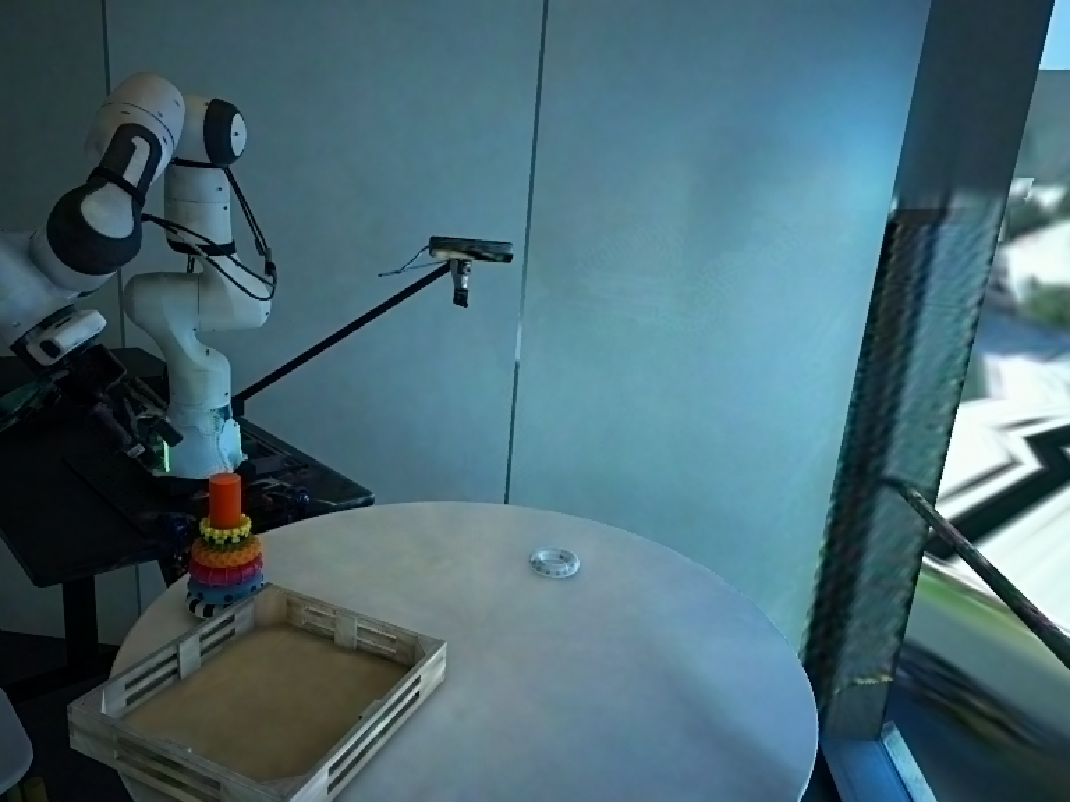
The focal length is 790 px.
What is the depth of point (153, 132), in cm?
112.5
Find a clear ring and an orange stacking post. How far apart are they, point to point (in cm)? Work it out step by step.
Clear ring: at (570, 567), depth ≈ 127.3 cm
Orange stacking post: at (220, 485), depth ≈ 104.2 cm
Offset in the image plane ≈ 50.0 cm
Depth offset = 127.3 - 104.2 = 23.1 cm
Total distance = sqrt(offset in the image plane^2 + depth offset^2) = sqrt(50.0^2 + 23.1^2) = 55.1 cm
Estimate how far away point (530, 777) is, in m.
0.844
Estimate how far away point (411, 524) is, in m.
1.415
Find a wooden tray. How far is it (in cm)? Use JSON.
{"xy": [294, 721], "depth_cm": 88.8}
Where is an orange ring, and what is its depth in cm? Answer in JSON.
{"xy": [236, 559], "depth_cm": 105.2}
